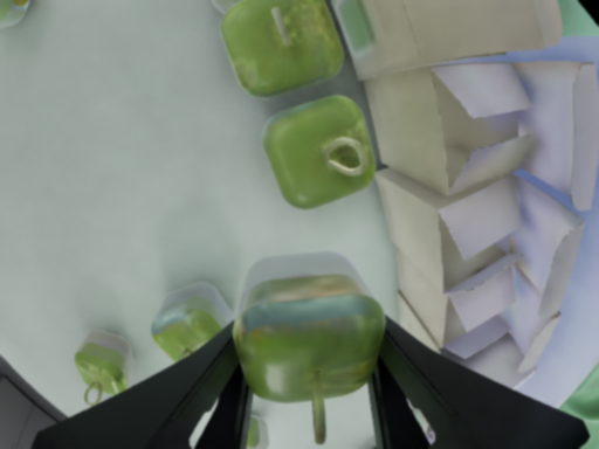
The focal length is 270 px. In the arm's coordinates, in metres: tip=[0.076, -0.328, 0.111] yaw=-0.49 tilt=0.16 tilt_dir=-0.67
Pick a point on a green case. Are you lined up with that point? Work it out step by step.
Green case: pixel (309, 142)
Spot straight below the gripper: (302, 301)
Error right in the picture ≈ 0.007 m
Error up in the picture ≈ 0.061 m
Picture right, in the arm's axes = (cos(yaw), sin(yaw)) = (cos(-0.49), sin(-0.49)) = (0.882, -0.471)
Picture up, in the arm's axes = (-sin(yaw), cos(yaw)) = (0.471, 0.882)
Move = error right · picture right + error up · picture up = 0.007 · (0.882, -0.471) + 0.061 · (0.471, 0.882) = (0.035, 0.051) m
New position = tip + move = (0.076, -0.328) + (0.035, 0.051) = (0.111, -0.277) m
Length of the move = √(0.035² + 0.051²) = 0.062 m
Lined up (within 0.02 m)? 0.062 ≥ 0.02, so no
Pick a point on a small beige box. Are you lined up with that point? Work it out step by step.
Small beige box: pixel (530, 219)
Spot straight below the gripper: (302, 301)
Error right in the picture ≈ 0.104 m
Error up in the picture ≈ 0.036 m
Picture right, in the arm's axes = (cos(yaw), sin(yaw)) = (cos(-0.49), sin(-0.49)) = (0.882, -0.471)
Picture up, in the arm's axes = (-sin(yaw), cos(yaw)) = (0.471, 0.882)
Move = error right · picture right + error up · picture up = 0.104 · (0.882, -0.471) + 0.036 · (0.471, 0.882) = (0.109, -0.017) m
New position = tip + move = (0.076, -0.328) + (0.109, -0.017) = (0.185, -0.345) m
Length of the move = √(0.109² + (-0.017)²) = 0.110 m
Lined up (within 0.02 m)? 0.110 ≥ 0.02, so no
